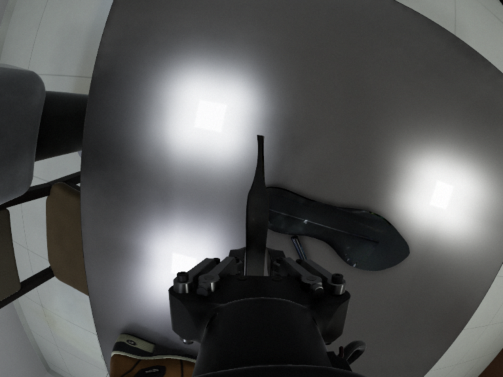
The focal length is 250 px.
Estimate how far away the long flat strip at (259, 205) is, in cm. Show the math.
True size ≈ 2.0 cm
Edge pixels: (246, 204), (269, 206)
Size in pixels = √((269 − 246)² + (206 − 204)²) = 23 px
Depth = focal length × true size / size in pixels = 250 × 2.0 / 23 = 21.7 cm
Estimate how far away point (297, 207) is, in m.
0.33
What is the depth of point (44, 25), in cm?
89.3
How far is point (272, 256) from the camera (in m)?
0.18
